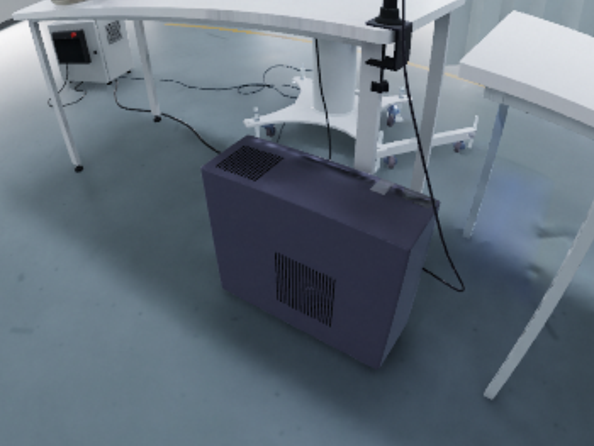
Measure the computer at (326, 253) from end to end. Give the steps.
True size ≈ 51.5 cm
Opposite edges: (208, 211), (417, 287)
Size in pixels = √((417 − 208)² + (287 − 211)²) = 222 px
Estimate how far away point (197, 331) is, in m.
1.20
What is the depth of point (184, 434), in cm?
99.6
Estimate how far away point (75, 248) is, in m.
1.46
